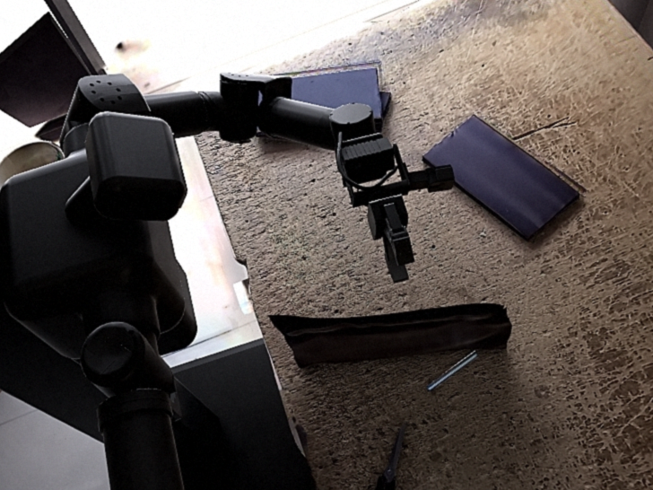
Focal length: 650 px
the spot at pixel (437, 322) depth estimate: 119.0 cm
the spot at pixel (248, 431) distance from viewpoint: 192.6 cm
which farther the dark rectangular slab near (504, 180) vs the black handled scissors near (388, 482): the dark rectangular slab
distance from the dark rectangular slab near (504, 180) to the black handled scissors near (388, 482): 70.1 cm
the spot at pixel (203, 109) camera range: 123.2 cm
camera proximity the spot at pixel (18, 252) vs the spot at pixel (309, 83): the spot at pixel (18, 252)
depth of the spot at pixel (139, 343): 82.0 cm
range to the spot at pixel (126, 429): 77.9 cm
